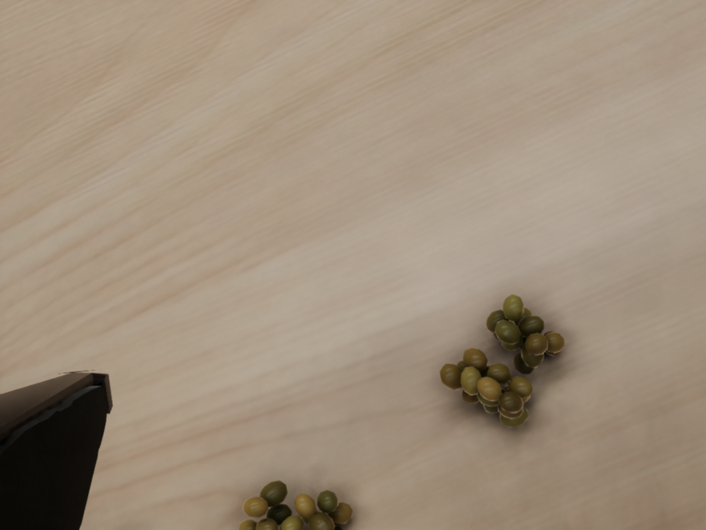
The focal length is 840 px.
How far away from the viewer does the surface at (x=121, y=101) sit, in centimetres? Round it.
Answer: ~22 centimetres
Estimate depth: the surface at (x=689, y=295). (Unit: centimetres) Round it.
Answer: ~16 centimetres
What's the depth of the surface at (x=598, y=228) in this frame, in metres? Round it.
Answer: ~0.17 metres
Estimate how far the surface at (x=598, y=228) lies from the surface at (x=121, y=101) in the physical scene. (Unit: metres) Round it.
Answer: ~0.13 metres
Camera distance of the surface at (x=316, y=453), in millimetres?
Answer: ~163 millimetres
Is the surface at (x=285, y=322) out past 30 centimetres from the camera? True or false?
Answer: false
